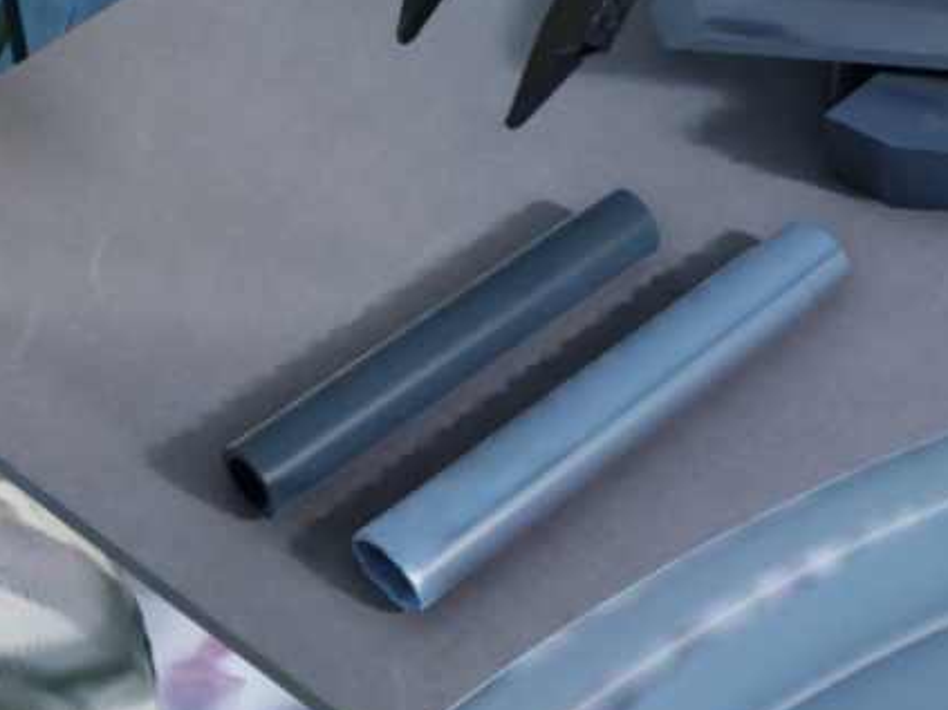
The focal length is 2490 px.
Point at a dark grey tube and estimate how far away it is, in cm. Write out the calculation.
Pixel: (402, 372)
Endpoints: (237, 491), (650, 212)
Span in the image = √((650 − 237)² + (491 − 212)²) = 498 px
True span ≈ 17.3 cm
Depth = focal length × true span / span in the image = 2490 × 17.3 / 498 = 86.5 cm
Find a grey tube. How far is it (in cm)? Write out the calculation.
Pixel: (610, 415)
Endpoints: (374, 582), (831, 239)
Span in the image = √((831 − 374)² + (582 − 239)²) = 571 px
True span ≈ 20.1 cm
Depth = focal length × true span / span in the image = 2490 × 20.1 / 571 = 87.7 cm
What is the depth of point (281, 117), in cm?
93.3
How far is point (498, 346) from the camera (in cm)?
83.7
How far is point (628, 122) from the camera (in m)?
0.938
